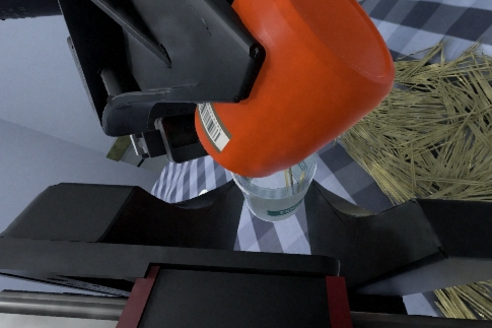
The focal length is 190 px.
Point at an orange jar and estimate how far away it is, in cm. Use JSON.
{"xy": [333, 43], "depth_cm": 3.7}
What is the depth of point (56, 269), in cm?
2.8
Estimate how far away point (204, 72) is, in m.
0.04
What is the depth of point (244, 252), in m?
0.03
